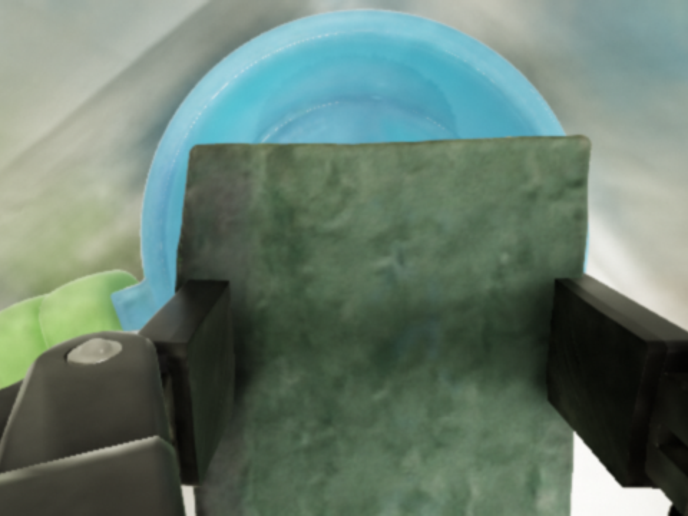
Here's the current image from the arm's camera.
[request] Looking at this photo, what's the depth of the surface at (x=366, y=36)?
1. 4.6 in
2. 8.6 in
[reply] 1. 4.6 in
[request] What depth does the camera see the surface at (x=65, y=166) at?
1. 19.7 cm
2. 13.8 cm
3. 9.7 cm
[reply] 2. 13.8 cm
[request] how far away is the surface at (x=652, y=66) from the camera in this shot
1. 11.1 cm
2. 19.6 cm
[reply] 1. 11.1 cm
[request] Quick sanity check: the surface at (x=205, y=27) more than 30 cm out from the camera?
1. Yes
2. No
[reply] 2. No
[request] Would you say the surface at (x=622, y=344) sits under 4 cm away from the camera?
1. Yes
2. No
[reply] 2. No
